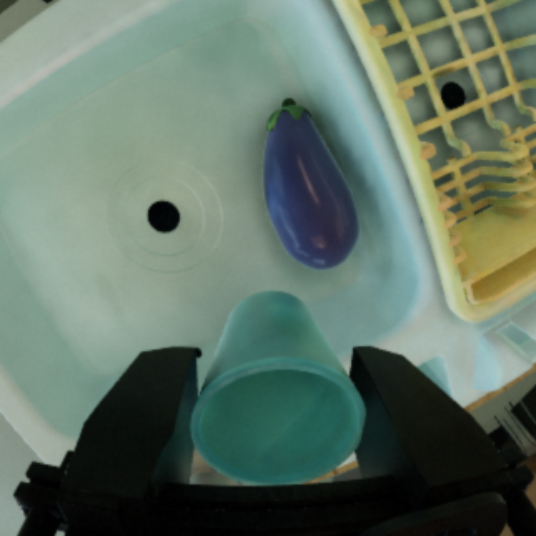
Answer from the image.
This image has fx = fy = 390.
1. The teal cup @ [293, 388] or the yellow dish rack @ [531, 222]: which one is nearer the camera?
the teal cup
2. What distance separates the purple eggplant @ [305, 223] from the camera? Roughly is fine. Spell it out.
seventeen centimetres
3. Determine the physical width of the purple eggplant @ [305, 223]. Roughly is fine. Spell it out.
four centimetres
